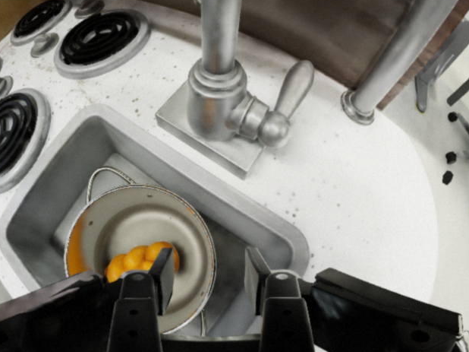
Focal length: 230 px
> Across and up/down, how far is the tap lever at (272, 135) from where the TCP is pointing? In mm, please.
The move is 41 millimeters right and 76 millimeters up.
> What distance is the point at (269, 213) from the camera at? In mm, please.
Somewhere near 172 millimeters.
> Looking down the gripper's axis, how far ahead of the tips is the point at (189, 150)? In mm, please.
Close to 68 millimeters.
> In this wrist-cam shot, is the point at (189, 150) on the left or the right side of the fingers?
I'd say left.
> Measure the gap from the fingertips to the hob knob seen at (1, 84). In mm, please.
Around 352 millimeters, I'd say.
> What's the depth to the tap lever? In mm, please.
The tap lever sits about 143 millimeters away.
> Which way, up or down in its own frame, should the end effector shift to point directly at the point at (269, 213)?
In the gripper frame, the vertical direction toward the point at (269, 213) is up.
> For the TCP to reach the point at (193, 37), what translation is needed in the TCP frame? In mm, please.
Roughly 18 millimeters left, 211 millimeters up and 119 millimeters forward.
